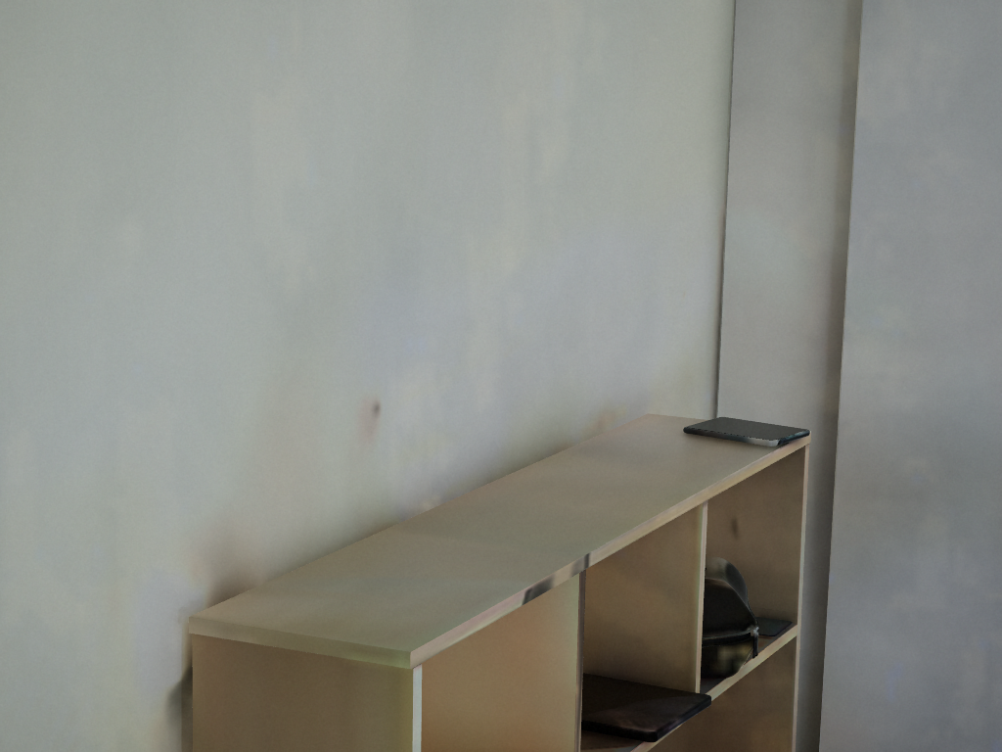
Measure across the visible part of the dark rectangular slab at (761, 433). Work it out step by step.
True size: about 15.0 cm
Edges: (695, 424), (798, 439)
Size in the image = sqrt((798 - 695)^2 + (439 - 424)^2) = 104 px
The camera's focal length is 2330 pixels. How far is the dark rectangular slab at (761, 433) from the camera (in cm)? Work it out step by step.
Distance = focal length * true size / size in the image = 2330 * 15.0 / 104 = 336.1 cm
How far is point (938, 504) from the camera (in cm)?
358.1
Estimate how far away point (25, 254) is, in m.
2.042
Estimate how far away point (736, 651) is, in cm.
302.8
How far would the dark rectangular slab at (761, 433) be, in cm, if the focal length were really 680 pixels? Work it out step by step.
Distance = focal length * true size / size in the image = 680 * 15.0 / 104 = 98.1 cm
